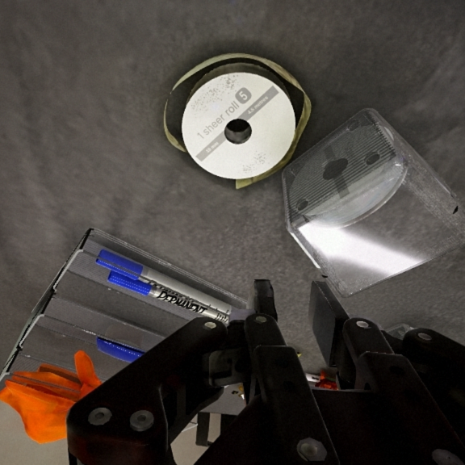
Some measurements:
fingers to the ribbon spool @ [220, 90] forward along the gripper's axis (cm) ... 8.6
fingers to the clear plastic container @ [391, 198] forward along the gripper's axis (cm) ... 4.8
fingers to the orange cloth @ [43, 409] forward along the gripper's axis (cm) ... 14.1
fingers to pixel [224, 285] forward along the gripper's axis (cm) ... 22.1
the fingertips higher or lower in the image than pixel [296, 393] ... higher
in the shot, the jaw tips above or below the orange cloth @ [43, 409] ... above
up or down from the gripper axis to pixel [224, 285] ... down
